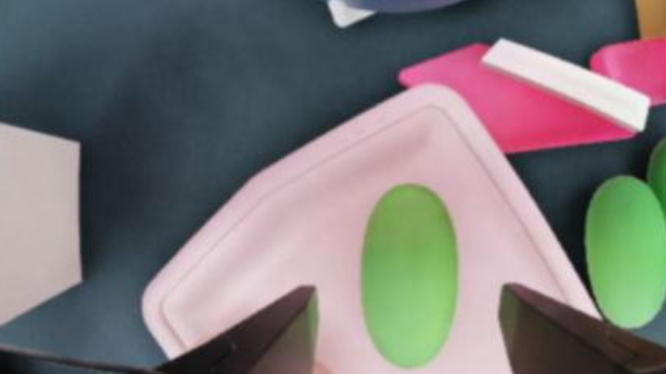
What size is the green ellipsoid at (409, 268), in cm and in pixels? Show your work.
Real size ≈ 6.0 cm
Endpoints: (409, 183), (409, 368)
Size in pixels = 368 − 183 = 185 px
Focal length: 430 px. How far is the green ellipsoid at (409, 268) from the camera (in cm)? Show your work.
Depth = focal length × real size ÷ size in pixels = 430 × 6.0 ÷ 185 = 13.9 cm
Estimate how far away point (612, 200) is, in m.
0.140
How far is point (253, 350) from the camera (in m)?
0.066
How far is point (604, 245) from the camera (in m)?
0.141
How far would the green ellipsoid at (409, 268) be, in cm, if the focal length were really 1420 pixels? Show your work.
Depth = focal length × real size ÷ size in pixels = 1420 × 6.0 ÷ 185 = 46.1 cm
